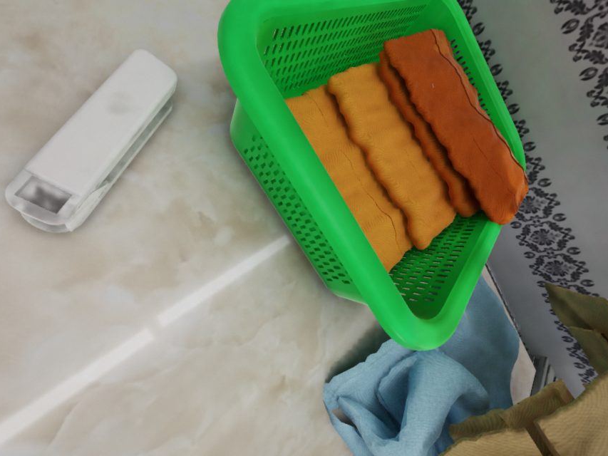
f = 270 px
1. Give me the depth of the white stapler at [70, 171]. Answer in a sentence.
The camera depth at the white stapler at [70, 171] is 14.6 cm.
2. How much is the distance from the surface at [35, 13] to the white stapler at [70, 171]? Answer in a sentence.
Measured point to point, the surface at [35, 13] and the white stapler at [70, 171] are 12.8 cm apart.
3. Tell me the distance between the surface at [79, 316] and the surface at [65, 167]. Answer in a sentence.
A string stretched from the surface at [79, 316] to the surface at [65, 167] would measure 8.7 cm.
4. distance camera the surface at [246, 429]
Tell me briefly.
The surface at [246, 429] is at a depth of 20.3 cm.
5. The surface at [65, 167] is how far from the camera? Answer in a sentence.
Along the camera's viewing axis, the surface at [65, 167] is 14.5 cm out.
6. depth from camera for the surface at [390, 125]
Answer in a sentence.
From the viewpoint of this photo, the surface at [390, 125] is 28.1 cm away.
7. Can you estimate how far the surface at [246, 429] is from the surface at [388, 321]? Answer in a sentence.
The real-world distance between the surface at [388, 321] and the surface at [246, 429] is approximately 13.6 cm.
